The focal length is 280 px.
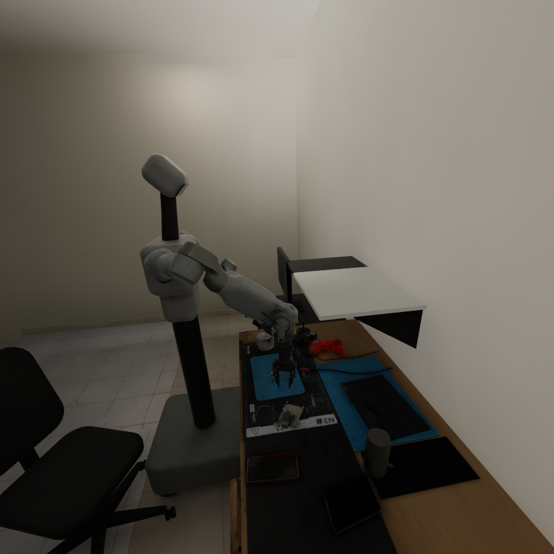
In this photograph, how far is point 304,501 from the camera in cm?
68.8

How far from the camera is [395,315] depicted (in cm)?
102.7

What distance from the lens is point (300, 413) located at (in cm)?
97.6

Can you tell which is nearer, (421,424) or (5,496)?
(421,424)

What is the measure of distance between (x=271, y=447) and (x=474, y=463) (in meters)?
0.614

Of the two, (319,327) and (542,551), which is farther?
(319,327)

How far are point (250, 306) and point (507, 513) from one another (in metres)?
0.874

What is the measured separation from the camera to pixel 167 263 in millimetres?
866

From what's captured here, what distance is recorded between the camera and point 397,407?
3.176 feet

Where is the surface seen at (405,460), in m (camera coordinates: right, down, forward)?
(0.392, 0.564, 0.777)

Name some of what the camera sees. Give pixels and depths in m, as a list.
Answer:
- red framed phone (271,467): 0.774 m
- grey cylindrical container (379,467): 0.714 m
- dark mat (384,414): 0.939 m
- blue silicone mat (334,389): 1.083 m
- black printed work mat (316,411): 0.982 m

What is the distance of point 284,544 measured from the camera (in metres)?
0.602

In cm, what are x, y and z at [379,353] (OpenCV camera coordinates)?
(50.7, 38.8, 130.6)

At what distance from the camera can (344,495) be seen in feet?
2.216

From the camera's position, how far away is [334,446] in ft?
2.750

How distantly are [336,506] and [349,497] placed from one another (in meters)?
0.042

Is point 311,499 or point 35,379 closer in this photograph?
point 311,499

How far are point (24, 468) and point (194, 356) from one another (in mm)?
867
